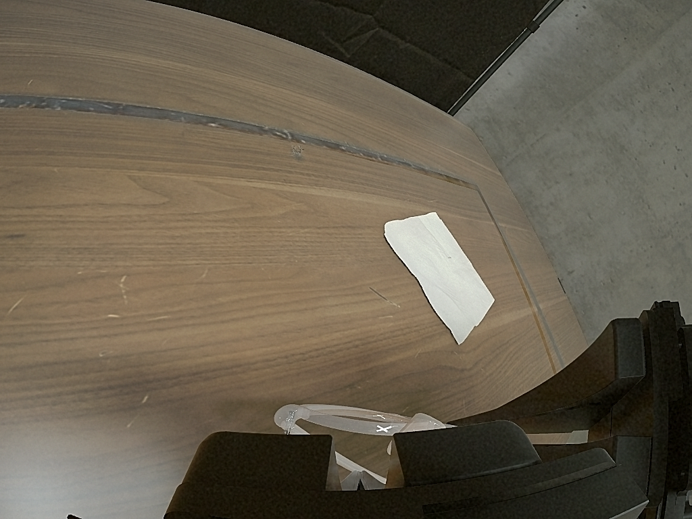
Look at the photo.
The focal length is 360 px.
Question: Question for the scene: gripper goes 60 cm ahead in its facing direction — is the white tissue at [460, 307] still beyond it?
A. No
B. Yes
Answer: A

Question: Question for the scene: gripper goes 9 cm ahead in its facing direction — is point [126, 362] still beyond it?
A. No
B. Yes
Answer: A

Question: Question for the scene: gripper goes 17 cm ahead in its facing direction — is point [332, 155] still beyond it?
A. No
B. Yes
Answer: B

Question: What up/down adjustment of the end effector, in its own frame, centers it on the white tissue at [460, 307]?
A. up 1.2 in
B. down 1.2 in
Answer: B

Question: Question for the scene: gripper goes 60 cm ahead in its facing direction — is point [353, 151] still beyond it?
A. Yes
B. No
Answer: B

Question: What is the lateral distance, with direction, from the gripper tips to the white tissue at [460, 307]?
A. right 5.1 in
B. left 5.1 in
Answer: A

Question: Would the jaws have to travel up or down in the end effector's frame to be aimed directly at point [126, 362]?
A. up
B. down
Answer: A

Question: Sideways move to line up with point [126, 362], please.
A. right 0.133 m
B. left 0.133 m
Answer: B

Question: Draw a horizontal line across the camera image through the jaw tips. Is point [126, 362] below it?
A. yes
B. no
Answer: B

